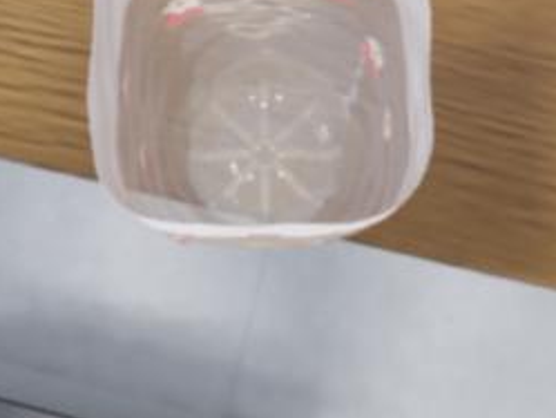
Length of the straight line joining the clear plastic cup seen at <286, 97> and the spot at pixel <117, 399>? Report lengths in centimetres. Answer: Approx. 70.8 cm
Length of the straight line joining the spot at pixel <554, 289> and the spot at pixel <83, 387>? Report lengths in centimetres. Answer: Approx. 74.8 cm
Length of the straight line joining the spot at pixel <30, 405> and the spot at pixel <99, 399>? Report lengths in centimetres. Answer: Approx. 13.6 cm
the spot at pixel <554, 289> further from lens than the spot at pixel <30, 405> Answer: No
